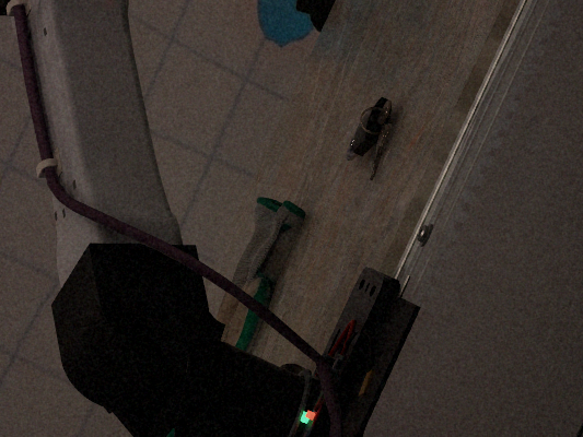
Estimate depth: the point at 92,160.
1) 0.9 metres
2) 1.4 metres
2)

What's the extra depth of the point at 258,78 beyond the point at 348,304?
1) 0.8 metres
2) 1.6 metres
1)

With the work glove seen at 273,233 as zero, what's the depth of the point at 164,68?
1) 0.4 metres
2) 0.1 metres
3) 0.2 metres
1)

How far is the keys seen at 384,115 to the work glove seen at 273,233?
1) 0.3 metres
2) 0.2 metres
2)

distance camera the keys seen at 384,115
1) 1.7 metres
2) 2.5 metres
1)

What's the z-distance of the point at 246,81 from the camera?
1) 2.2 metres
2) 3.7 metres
1)

